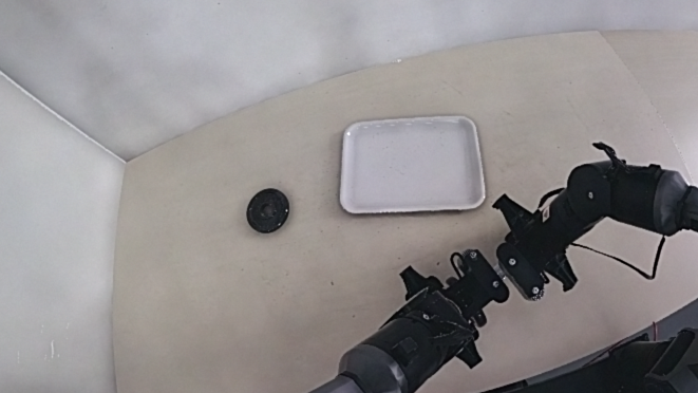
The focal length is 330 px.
**Question:** How much is the width of the white tray at pixel column 421, row 158 in metres? Round it. Tell me briefly.
**Answer:** Best guess: 0.26 metres.

